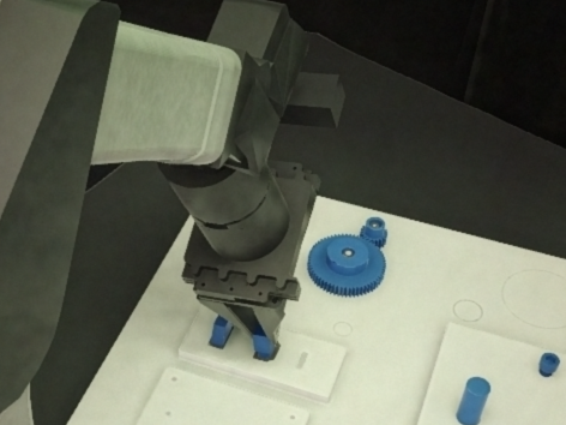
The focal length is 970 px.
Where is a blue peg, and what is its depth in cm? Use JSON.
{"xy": [474, 403], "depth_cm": 64.9}
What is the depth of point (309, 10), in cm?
141.1
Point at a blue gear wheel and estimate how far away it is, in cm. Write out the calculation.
Position in the image: (368, 258)
Edge pixels: (307, 261), (384, 269)
Size in pixels = √((384 − 307)² + (269 − 261)²) = 77 px
Real size ≈ 6.2 cm
Distance = focal length × real size ÷ size in pixels = 970 × 6.2 ÷ 77 = 78.1 cm
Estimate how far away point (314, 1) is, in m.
1.402
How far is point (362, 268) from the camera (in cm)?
76.9
